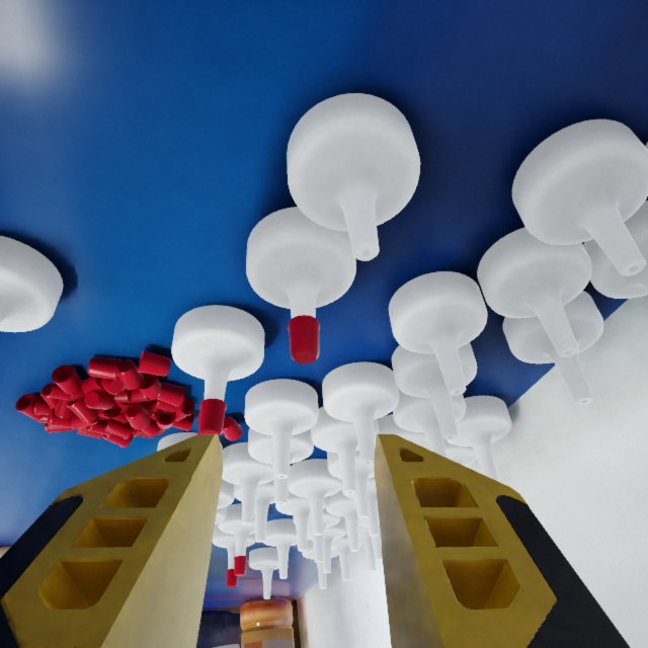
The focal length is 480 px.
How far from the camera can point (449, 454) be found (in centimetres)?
24.3

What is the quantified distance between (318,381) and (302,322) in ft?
0.285

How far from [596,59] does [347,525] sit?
26.9 cm

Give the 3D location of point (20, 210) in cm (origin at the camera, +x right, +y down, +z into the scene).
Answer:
(-8.2, -3.1, 12.9)

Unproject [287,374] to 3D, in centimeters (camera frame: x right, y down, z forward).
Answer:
(-1.5, 2.1, 20.0)

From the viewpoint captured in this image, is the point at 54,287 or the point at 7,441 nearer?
the point at 54,287

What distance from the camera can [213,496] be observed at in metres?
0.121

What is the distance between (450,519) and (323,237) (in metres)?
0.075

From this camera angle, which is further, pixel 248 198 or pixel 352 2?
pixel 248 198

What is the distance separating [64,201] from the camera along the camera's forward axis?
0.420 ft

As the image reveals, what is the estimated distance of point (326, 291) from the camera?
14.2 centimetres

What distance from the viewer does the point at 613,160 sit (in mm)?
113

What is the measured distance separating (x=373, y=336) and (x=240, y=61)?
0.352ft

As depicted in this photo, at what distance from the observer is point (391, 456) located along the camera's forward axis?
11.1 centimetres

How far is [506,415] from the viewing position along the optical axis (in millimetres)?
221

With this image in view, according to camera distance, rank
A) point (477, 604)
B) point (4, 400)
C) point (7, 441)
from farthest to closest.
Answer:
point (7, 441) → point (4, 400) → point (477, 604)

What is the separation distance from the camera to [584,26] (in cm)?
10.1
